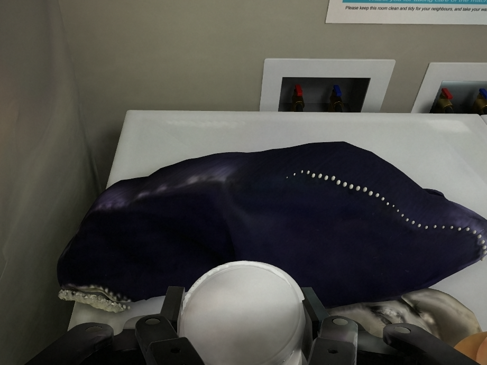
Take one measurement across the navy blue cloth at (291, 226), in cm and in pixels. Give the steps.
Actual size ≈ 49.6 cm
Endpoints: (73, 236), (484, 218)
Size in pixels = √((484 - 73)² + (236 - 218)²) = 411 px
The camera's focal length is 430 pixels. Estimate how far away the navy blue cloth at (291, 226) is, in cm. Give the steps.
Depth = focal length × actual size / size in pixels = 430 × 49.6 / 411 = 51.9 cm
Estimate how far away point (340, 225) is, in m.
0.482
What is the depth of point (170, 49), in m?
0.892
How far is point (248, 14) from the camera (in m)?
0.843
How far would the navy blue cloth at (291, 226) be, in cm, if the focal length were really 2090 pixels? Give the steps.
Depth = focal length × actual size / size in pixels = 2090 × 49.6 / 411 = 252.2 cm
